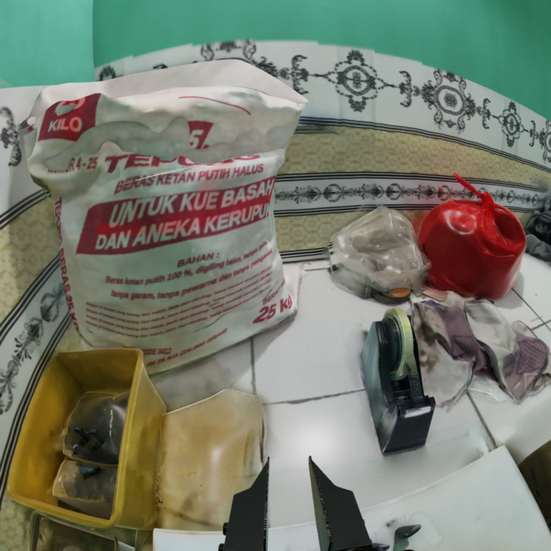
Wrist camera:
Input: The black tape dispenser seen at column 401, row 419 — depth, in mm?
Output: 248 mm
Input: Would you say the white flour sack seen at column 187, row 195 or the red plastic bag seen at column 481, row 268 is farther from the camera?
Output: the red plastic bag
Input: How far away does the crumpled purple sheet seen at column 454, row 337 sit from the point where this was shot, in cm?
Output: 38.1 cm
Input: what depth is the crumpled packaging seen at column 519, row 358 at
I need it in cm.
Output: 31.9 cm
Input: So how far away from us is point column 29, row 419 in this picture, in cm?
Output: 19.8 cm
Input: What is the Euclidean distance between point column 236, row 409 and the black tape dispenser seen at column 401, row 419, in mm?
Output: 202 mm
